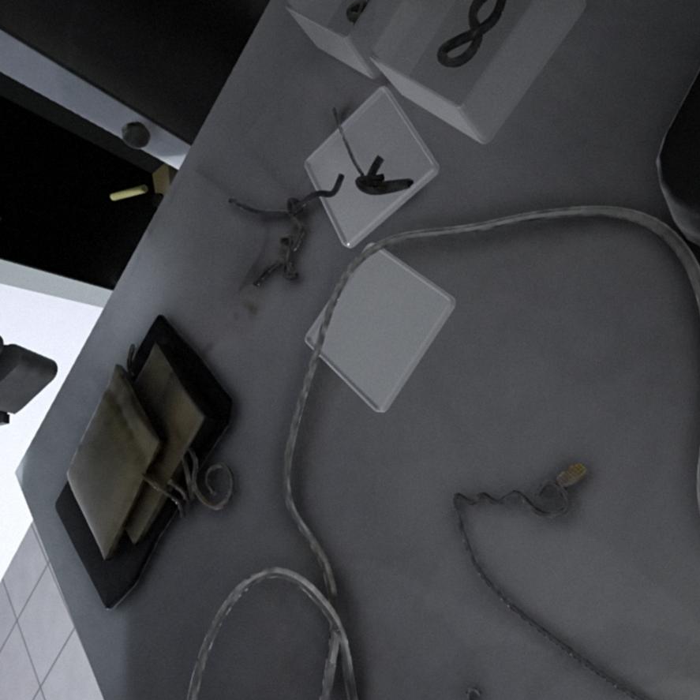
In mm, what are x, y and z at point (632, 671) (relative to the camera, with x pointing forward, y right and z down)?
(151, 82, 93)

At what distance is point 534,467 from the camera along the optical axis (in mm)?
176

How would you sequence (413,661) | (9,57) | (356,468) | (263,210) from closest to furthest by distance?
(413,661) → (356,468) → (263,210) → (9,57)

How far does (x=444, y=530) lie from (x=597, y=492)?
2.14 inches

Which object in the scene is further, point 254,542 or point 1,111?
point 1,111

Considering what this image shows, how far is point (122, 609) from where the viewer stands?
28.2 cm

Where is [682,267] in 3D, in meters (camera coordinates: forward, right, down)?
(0.162, 0.103, -0.026)

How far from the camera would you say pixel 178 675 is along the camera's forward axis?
25.0cm

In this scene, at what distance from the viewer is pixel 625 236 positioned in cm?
17.3

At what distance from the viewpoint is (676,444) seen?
15.5 centimetres

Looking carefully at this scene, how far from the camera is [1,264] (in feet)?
2.407

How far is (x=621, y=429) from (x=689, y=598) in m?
0.049

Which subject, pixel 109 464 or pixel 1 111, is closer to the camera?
pixel 109 464

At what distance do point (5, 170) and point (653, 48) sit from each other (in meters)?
0.952

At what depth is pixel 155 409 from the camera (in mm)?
272

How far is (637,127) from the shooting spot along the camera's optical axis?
177mm

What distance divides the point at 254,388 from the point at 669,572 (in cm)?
18.0
